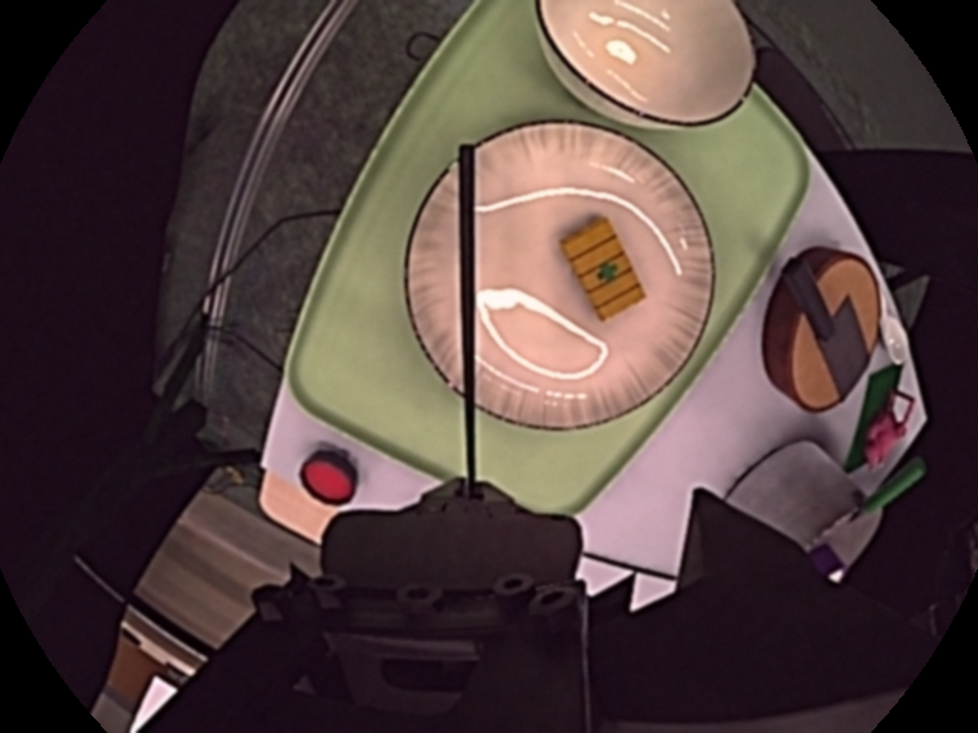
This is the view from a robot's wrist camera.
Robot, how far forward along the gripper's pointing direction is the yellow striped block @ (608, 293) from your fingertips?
0.6 cm

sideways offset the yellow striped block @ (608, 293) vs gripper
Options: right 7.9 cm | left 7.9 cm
right 7.9 cm

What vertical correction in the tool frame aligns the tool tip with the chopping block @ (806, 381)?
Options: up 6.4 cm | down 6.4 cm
up 6.4 cm

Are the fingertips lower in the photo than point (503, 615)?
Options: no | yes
no

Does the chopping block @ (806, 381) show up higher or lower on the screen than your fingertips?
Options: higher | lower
higher

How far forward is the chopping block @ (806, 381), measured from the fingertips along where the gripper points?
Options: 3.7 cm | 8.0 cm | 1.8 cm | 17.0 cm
1.8 cm

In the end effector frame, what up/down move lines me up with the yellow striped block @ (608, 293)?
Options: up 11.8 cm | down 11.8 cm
up 11.8 cm

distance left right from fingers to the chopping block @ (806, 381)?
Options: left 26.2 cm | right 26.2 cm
right 26.2 cm

